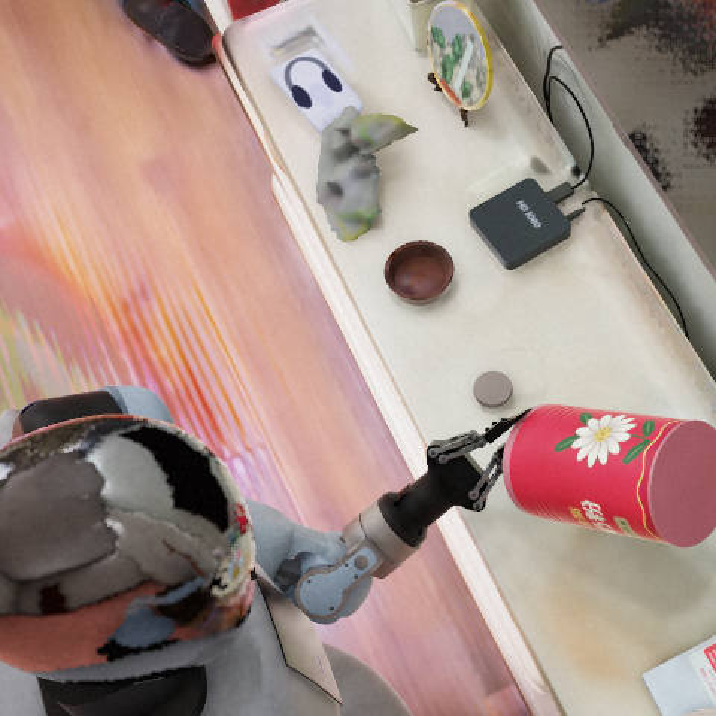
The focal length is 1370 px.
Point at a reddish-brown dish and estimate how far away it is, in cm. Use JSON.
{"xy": [421, 260], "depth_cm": 177.1}
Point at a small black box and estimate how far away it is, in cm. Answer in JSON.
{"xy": [516, 237], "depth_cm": 176.5}
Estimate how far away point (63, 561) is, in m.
0.720
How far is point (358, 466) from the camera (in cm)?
212.9
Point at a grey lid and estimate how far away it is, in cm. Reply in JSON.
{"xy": [491, 396], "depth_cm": 166.2}
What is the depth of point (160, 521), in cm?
74.0
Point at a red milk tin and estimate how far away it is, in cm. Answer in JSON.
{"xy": [642, 492], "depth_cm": 135.7}
